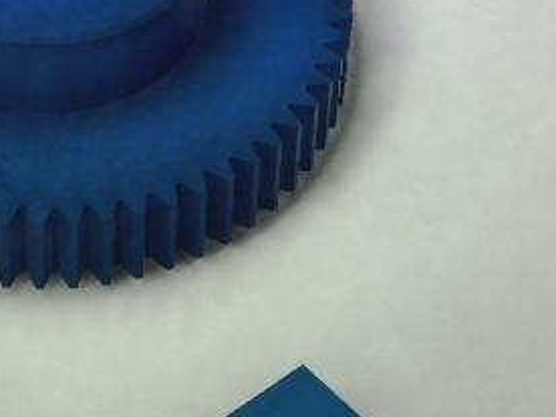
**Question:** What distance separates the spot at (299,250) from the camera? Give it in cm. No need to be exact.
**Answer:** 32

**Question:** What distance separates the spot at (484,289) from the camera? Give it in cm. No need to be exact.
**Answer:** 32

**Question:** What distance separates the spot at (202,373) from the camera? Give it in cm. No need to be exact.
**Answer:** 31

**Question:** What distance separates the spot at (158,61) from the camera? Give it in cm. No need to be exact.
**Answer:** 32

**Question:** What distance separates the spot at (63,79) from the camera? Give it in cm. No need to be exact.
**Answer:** 31

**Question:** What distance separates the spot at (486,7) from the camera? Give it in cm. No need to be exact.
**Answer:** 34

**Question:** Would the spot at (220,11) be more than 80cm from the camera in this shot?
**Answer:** No

